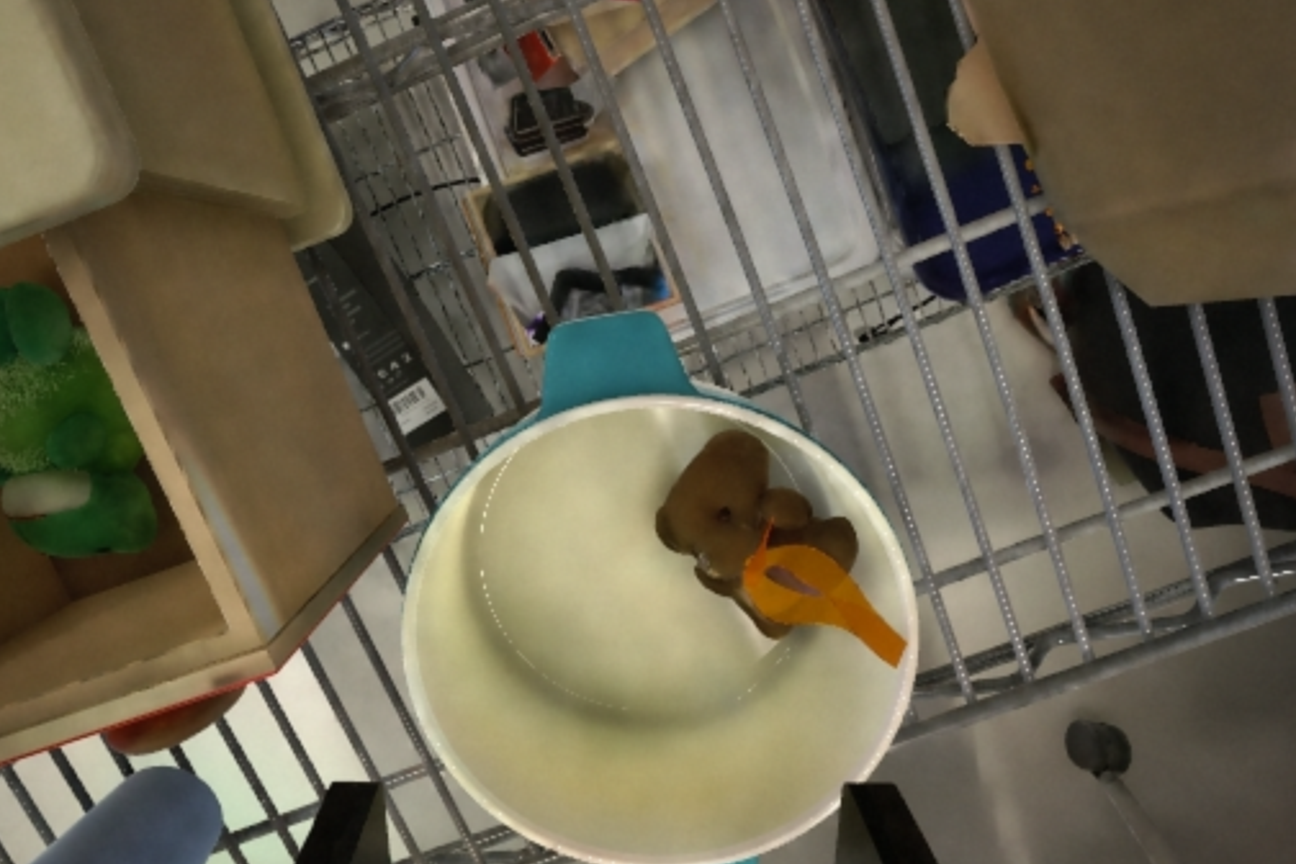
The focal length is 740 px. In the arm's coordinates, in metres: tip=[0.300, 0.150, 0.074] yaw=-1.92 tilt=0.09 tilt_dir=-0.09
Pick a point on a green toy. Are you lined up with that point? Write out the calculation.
Green toy: pixel (68, 477)
Spot straight below the gripper: (612, 544)
Gap right in the picture ~ -0.144 m
Gap up in the picture ~ 0.032 m
Picture right, in the arm's axes = (cos(yaw), sin(yaw)) = (cos(-1.92), sin(-1.92)) = (-0.342, -0.940)
Picture up, in the arm's axes = (-sin(yaw), cos(yaw)) = (0.940, -0.342)
Move = gap right * picture right + gap up * picture up = -0.144 * (-0.342, -0.940) + 0.032 * (0.940, -0.342) = (0.079, 0.124) m
New position = tip + move = (0.300, 0.150) + (0.079, 0.124) = (0.379, 0.274) m
Length of the move = sqrt(0.079**2 + 0.124**2) = 0.147 m
Lined up (within 0.02 m)? 0.147 >= 0.02, so no
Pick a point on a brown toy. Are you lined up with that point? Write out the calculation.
Brown toy: pixel (736, 543)
Spot straight below the gripper: (612, 544)
Gap right in the picture ~ 0.034 m
Gap up in the picture ~ 0.011 m
Picture right, in the arm's axes = (cos(yaw), sin(yaw)) = (cos(-1.92), sin(-1.92)) = (-0.342, -0.940)
Picture up, in the arm's axes = (-sin(yaw), cos(yaw)) = (0.940, -0.342)
Move = gap right * picture right + gap up * picture up = 0.034 * (-0.342, -0.940) + 0.011 * (0.940, -0.342) = (-0.001, -0.036) m
New position = tip + move = (0.300, 0.150) + (-0.001, -0.036) = (0.299, 0.114) m
Length of the move = sqrt((-0.001)**2 + (-0.036)**2) = 0.036 m
Lined up (within 0.02 m)? 0.036 >= 0.02, so no
